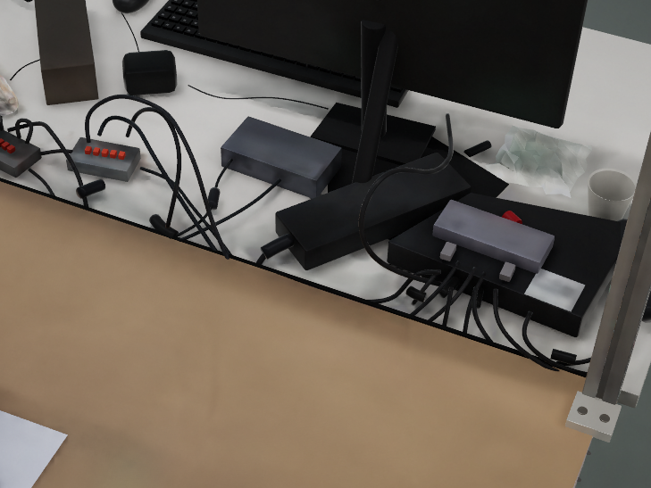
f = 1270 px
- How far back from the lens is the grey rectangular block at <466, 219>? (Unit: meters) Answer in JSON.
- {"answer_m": 1.62}
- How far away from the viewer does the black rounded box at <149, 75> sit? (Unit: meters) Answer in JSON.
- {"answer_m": 1.86}
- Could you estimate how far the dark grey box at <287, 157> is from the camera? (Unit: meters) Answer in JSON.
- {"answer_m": 1.74}
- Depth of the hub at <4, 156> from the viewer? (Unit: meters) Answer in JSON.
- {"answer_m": 1.75}
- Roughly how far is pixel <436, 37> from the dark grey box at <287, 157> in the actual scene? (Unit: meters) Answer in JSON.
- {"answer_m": 0.26}
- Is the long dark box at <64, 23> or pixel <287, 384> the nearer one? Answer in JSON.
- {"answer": "pixel <287, 384>"}
